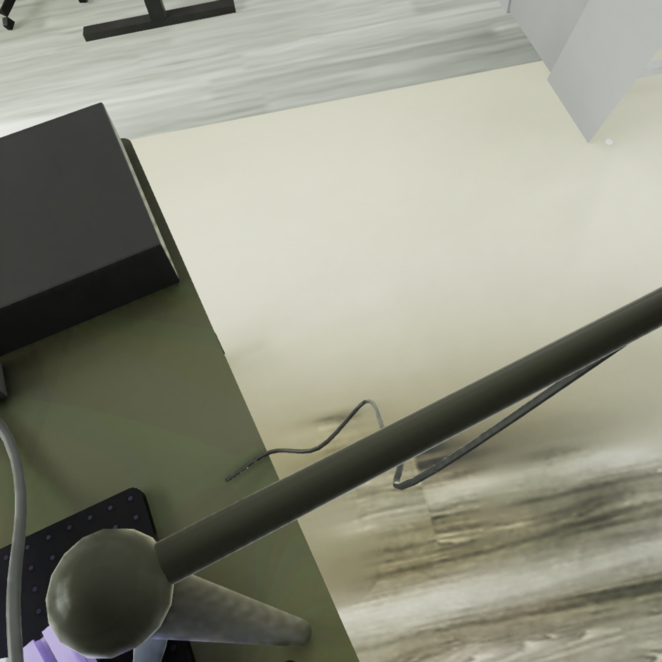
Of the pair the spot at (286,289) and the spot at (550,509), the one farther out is the spot at (286,289).
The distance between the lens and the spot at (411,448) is 0.7 feet.
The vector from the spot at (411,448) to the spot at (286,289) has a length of 5.2 feet.
